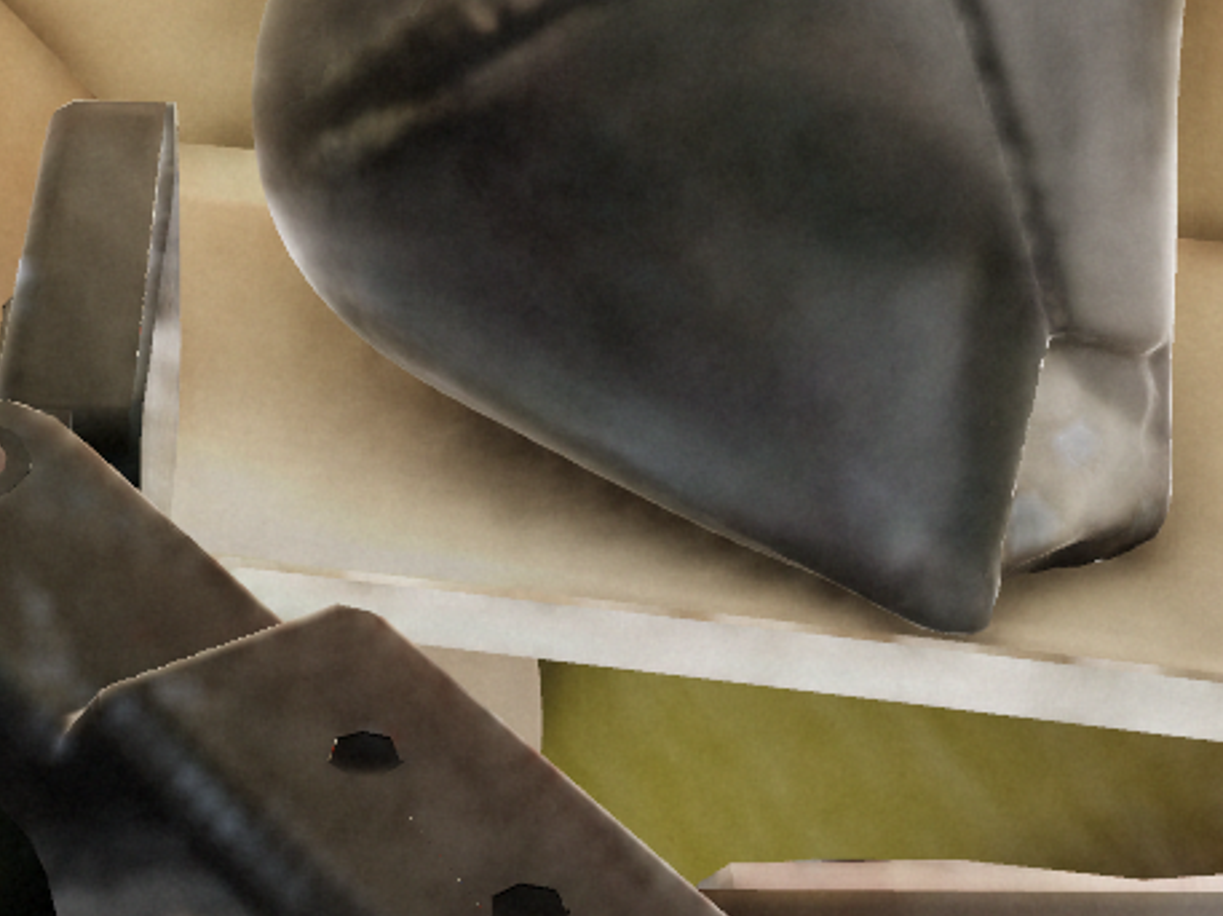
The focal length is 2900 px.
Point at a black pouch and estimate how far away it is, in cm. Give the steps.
Location: (766, 65)
Edge pixels: (251, 109), (1177, 171)
Apparent span = sqrt((1177 - 251)^2 + (171 - 109)^2) = 928 px
True span ≈ 5.8 cm
Distance = focal length * true span / apparent span = 2900 * 5.8 / 928 = 18.1 cm
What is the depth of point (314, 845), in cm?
8.9
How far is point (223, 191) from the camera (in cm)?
22.5
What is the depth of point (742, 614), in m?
0.174
